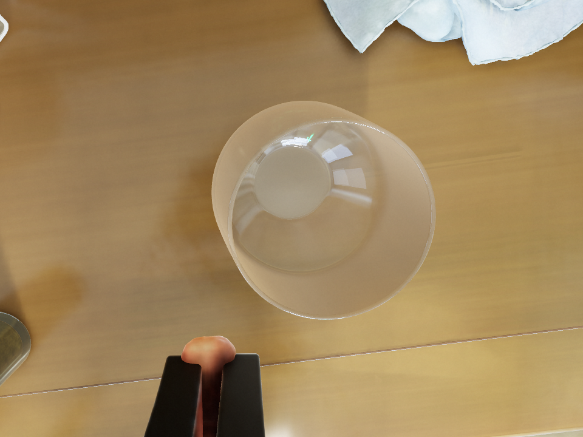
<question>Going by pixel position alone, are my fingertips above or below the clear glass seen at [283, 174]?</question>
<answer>below</answer>
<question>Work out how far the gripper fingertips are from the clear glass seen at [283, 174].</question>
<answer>roughly 0.165 m</answer>
